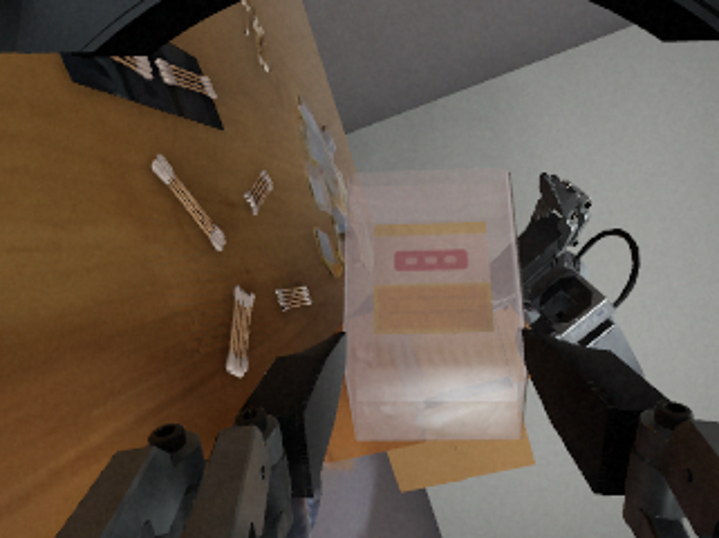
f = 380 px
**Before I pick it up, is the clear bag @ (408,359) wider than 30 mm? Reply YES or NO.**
YES

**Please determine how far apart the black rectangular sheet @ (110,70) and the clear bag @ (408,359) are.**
About 253 mm

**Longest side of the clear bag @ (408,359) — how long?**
About 93 mm

